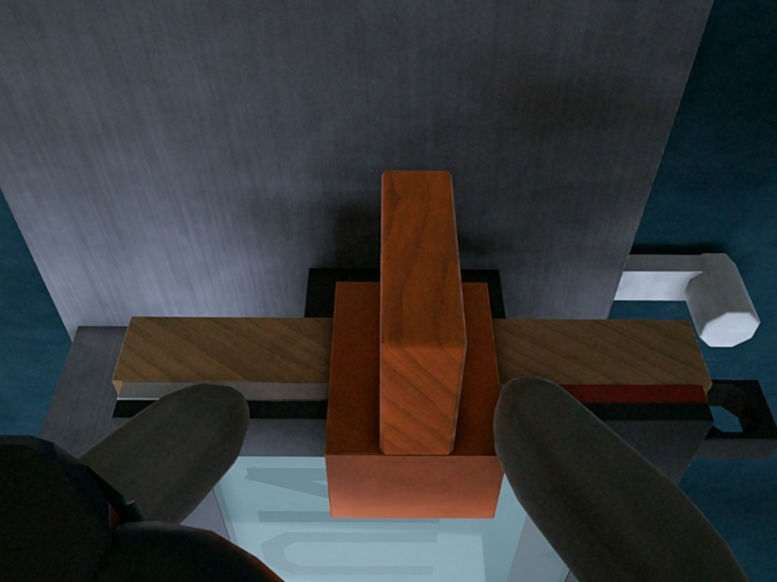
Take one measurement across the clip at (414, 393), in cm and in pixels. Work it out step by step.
Physical span ≈ 6.2 cm
Endpoints: (414, 518), (415, 171)
Span in the image = sqrt((415 - 414)^2 + (518 - 171)^2) = 347 px
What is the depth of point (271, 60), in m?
0.163
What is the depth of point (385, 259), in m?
0.116
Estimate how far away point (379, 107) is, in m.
0.171
